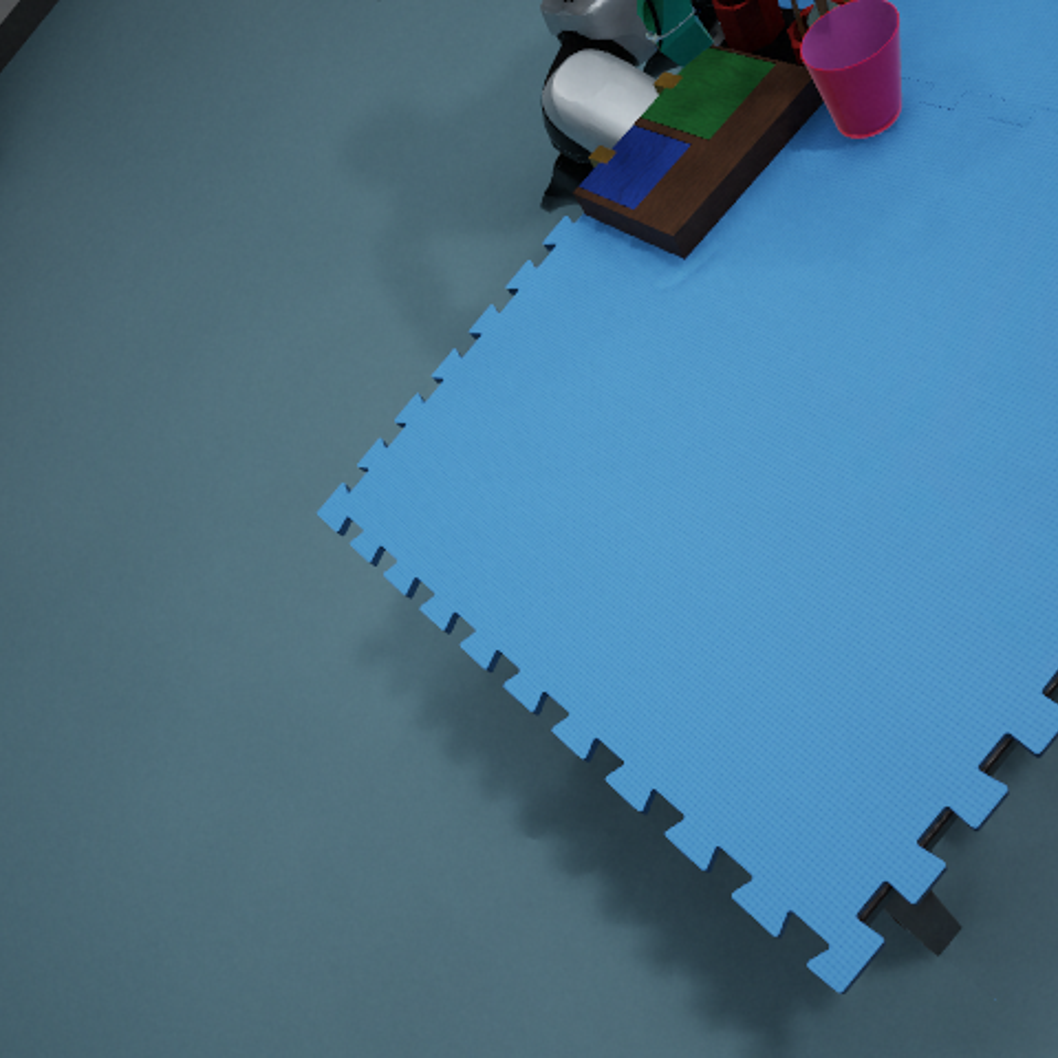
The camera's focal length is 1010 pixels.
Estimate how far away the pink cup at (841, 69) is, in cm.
78.7
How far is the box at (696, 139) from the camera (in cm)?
87.2
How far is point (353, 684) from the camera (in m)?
1.37
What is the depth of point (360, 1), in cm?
214.8
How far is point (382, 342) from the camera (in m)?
1.64
